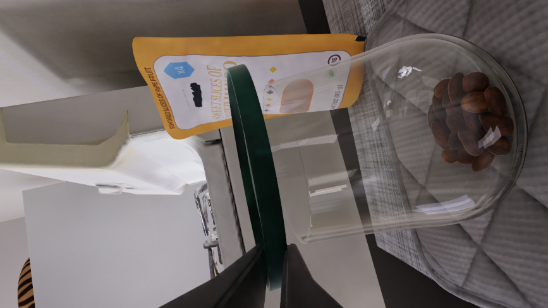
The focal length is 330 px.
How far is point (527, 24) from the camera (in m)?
0.137
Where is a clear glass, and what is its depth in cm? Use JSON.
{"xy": [375, 133], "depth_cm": 11.4}
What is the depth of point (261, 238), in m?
0.164
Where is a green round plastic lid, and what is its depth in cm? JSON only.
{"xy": [256, 157], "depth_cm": 9.4}
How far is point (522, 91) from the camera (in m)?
0.145
